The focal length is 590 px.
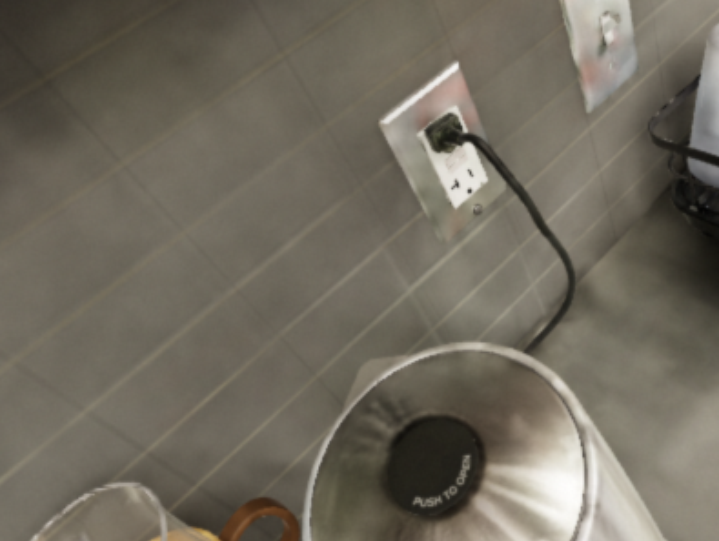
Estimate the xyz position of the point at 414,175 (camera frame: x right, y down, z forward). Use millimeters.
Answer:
(37, -63, 383)

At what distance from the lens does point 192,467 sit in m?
0.399

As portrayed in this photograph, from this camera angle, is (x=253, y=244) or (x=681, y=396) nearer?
(x=253, y=244)

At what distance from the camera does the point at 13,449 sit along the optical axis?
0.336 metres

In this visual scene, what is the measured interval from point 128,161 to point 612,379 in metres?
0.382

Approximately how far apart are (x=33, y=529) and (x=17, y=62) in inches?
9.69

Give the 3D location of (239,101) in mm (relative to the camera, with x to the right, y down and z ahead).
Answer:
(-60, -88, 312)

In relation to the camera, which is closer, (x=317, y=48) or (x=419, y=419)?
(x=419, y=419)

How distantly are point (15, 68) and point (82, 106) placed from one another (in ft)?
0.091

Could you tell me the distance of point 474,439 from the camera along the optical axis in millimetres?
221

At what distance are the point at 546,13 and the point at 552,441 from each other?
305 millimetres

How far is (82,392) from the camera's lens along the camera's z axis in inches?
13.42

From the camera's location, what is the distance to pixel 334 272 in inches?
15.35

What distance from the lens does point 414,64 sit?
1.157ft

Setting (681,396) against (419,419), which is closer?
(419,419)

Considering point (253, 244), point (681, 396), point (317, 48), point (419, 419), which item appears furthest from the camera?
point (681, 396)

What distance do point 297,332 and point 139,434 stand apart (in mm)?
103

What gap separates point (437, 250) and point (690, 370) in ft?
0.727

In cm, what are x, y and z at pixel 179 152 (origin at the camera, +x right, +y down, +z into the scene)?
(-8.7, -6.0, 30.9)

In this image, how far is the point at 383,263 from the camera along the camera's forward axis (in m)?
0.408

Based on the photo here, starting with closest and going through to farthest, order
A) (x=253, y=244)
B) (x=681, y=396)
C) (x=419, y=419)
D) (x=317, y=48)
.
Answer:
(x=419, y=419) → (x=317, y=48) → (x=253, y=244) → (x=681, y=396)

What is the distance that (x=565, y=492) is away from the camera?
199 millimetres

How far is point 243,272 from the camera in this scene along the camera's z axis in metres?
0.357
